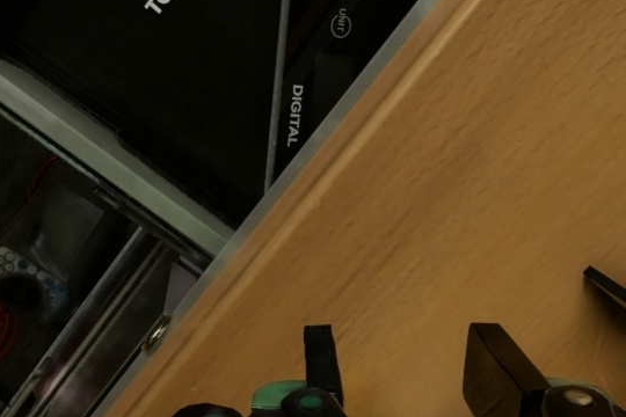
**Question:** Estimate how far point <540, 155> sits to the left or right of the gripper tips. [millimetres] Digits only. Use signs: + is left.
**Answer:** -64

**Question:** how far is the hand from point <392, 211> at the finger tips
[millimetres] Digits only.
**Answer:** 88

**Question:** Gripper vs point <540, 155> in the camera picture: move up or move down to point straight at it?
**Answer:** up

